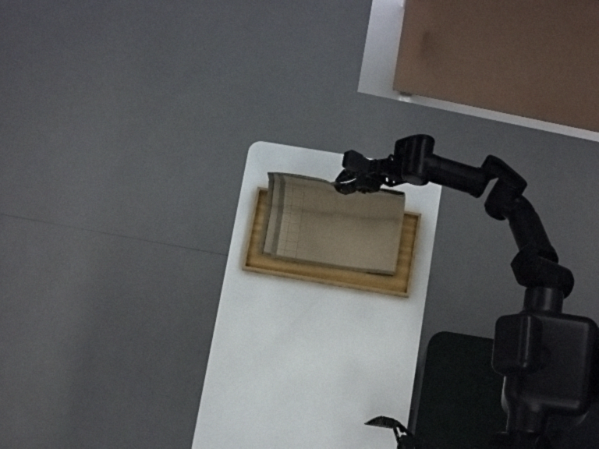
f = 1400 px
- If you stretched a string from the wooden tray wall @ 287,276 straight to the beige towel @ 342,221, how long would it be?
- ~0.24 m
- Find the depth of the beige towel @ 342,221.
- ~4.20 m
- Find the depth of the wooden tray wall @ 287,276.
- ~4.15 m
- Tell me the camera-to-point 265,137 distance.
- ~5.16 m
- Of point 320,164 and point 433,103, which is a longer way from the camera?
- point 433,103
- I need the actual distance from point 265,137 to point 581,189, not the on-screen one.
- ~1.16 m
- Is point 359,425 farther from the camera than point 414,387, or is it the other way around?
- point 414,387
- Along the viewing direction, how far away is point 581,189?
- ~5.09 m
